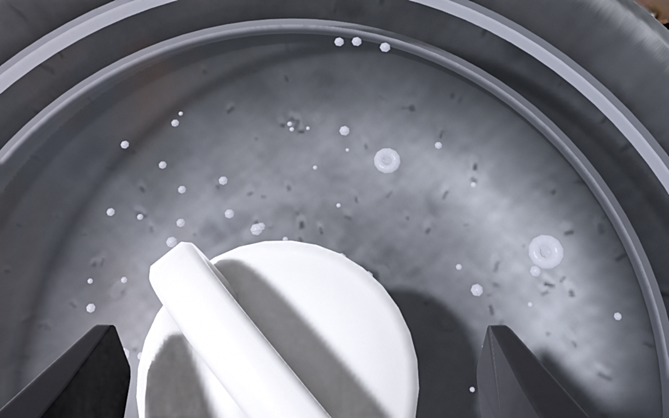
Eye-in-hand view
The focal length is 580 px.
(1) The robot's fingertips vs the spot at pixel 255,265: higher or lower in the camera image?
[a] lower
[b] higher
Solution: [a]
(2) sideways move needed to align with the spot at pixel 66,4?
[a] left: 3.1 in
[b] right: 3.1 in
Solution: [a]
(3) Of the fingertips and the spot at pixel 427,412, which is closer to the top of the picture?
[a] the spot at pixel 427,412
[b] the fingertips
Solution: [b]
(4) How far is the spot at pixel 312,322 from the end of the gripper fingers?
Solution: 0.5 in
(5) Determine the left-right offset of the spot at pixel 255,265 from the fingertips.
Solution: left: 0.4 in
